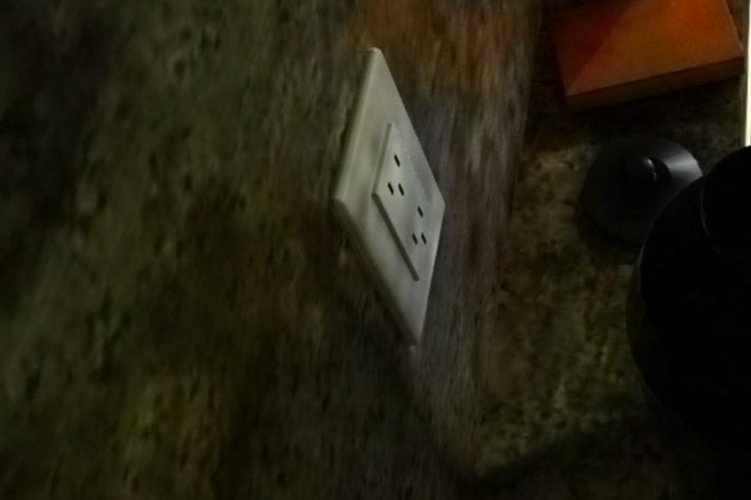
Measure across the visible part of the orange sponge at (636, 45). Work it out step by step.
Actual span: about 10.9 cm
Endpoints: (558, 63), (734, 23)
Span in pixels = sqrt((734 - 558)^2 + (63 - 23)^2) = 180 px
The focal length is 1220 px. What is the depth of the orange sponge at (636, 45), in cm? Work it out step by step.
Distance from the camera = focal length * actual span / span in pixels = 1220 * 10.9 / 180 = 73.9 cm
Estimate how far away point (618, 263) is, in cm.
67.3
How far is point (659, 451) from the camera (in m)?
0.607
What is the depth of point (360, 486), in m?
0.449
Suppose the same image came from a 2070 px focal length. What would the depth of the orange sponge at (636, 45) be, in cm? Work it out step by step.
Distance from the camera = focal length * actual span / span in pixels = 2070 * 10.9 / 180 = 125.3 cm
